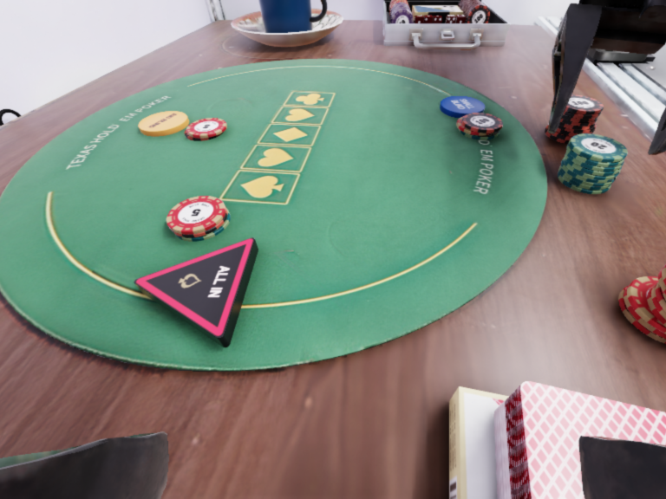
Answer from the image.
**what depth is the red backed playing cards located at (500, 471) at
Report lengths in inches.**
4.1 in

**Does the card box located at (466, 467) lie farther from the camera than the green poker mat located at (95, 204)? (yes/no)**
no

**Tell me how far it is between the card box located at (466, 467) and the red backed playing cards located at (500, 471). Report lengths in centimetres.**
1.2 cm

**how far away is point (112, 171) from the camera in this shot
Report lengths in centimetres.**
29.4 cm

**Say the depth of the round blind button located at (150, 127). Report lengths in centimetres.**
33.8 cm

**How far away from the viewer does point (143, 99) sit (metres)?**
0.410 m

